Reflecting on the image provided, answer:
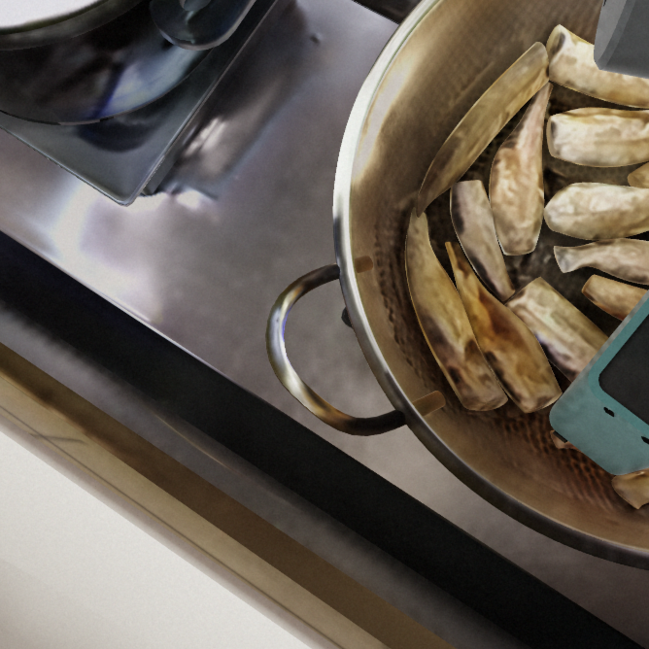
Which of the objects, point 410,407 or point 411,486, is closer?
point 410,407

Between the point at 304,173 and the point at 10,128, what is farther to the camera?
the point at 304,173

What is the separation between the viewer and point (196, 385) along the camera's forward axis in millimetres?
571

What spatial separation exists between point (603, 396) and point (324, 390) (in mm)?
298

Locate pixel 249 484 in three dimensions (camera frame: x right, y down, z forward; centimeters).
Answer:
(-4.3, 9.1, 42.6)

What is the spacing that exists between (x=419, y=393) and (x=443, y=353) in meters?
0.03

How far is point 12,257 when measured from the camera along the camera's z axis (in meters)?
0.60

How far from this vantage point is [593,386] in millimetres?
273

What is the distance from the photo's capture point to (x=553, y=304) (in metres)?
0.46

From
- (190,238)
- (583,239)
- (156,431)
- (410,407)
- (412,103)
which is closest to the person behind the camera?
(410,407)

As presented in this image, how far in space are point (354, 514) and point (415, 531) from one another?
0.04 metres

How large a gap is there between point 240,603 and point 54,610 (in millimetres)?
58

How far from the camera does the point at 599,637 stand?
20.24 inches

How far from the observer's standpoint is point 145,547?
0.756 ft

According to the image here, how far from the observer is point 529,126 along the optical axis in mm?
476

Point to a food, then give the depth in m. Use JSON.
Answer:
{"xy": [519, 208], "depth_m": 0.469}

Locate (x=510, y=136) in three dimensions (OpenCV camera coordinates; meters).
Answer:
(0.117, -0.118, 0.477)

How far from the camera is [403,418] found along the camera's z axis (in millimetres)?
373
